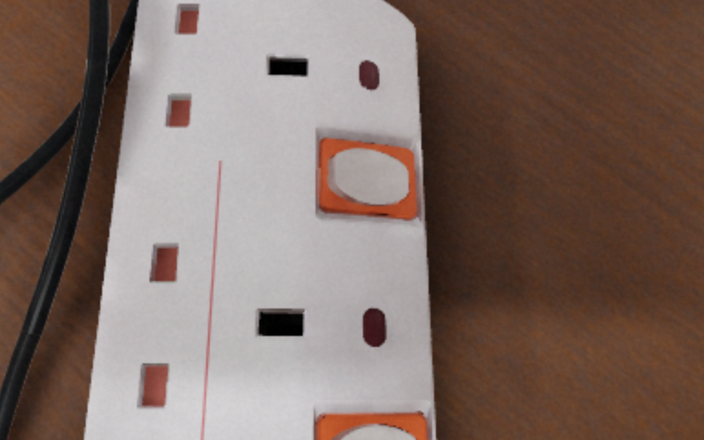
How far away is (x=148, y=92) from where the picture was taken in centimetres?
10.9

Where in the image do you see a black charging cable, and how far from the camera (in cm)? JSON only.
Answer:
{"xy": [73, 194], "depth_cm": 9.8}

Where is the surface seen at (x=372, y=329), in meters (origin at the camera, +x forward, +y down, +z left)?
(0.100, 0.021, -0.003)

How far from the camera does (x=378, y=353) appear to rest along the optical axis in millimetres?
100

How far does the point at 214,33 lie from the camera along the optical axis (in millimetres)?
114

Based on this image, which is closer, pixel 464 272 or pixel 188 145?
pixel 188 145

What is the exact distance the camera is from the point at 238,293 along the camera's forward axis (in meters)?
0.098

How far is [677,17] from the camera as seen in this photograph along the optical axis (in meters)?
0.161

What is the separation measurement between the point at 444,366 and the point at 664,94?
3.91 inches

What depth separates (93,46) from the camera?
10.2 cm

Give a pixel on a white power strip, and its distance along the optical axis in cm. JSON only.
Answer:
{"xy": [228, 307], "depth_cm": 9.7}

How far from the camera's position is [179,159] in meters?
0.105

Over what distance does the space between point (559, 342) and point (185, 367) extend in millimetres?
87

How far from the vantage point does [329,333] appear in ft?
0.321

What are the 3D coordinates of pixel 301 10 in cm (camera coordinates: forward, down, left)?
(11.7, -4.6, 1.2)

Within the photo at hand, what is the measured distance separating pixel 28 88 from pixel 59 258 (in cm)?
6.4

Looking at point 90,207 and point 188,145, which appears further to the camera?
point 90,207

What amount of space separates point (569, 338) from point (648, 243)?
0.110 feet
